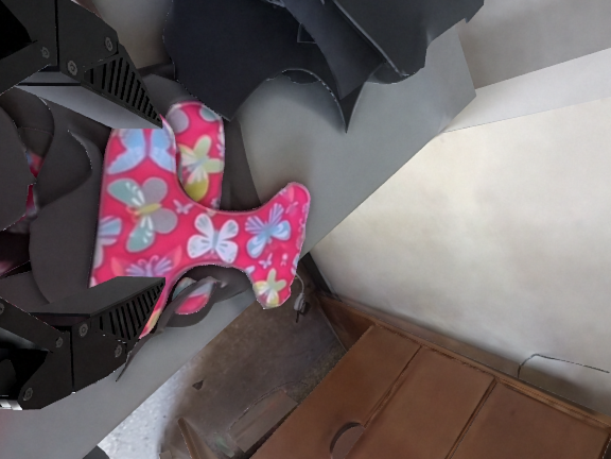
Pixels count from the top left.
I need to know which of the wooden drawer located at <349, 387> and the surface at <103, 187> is farther from the camera.
Answer:
the wooden drawer located at <349, 387>
7 in: is the grey offcut located at <66, 225> farther than that from the camera? True or false?
Answer:
true
Compare the surface at <383, 439> with the surface at <255, 288>: which one is closer to the camera?
Answer:
the surface at <255, 288>
